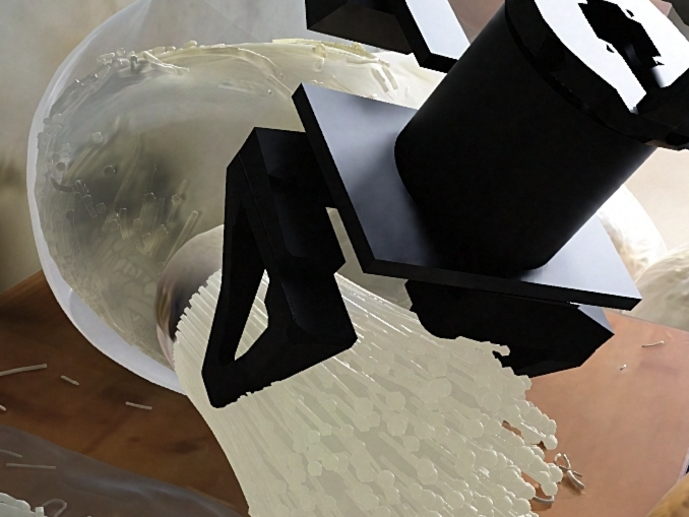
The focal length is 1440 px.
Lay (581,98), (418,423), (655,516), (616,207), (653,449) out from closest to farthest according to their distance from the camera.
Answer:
(581,98) < (418,423) < (655,516) < (653,449) < (616,207)

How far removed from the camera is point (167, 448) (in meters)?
0.629

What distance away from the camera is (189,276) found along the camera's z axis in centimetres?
48.5

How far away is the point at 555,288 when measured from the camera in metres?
0.410

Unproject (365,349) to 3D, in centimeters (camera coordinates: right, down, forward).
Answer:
(0.6, 2.6, 40.9)

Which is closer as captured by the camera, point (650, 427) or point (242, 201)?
point (242, 201)

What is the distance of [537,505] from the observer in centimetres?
62.2

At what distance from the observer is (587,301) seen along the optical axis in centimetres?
42.1

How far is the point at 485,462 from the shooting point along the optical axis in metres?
0.405

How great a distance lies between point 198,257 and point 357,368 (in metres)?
0.096

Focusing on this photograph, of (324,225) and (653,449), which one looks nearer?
(324,225)

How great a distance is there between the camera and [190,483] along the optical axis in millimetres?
606

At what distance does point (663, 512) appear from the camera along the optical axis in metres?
0.594

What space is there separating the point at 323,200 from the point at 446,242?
45 millimetres

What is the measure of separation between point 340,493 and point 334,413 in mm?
25

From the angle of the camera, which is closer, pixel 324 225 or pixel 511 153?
pixel 511 153

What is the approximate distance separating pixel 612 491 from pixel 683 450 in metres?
0.059

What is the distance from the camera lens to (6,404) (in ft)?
2.123

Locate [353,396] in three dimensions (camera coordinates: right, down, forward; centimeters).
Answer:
(0.2, 3.8, 39.5)

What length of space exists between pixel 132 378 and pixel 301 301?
30.9 centimetres

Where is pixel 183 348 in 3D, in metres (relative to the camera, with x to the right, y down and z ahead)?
(-0.054, 0.030, 0.482)

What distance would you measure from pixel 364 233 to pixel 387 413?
0.056 metres

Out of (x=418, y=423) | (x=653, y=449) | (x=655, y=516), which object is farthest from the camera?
(x=653, y=449)
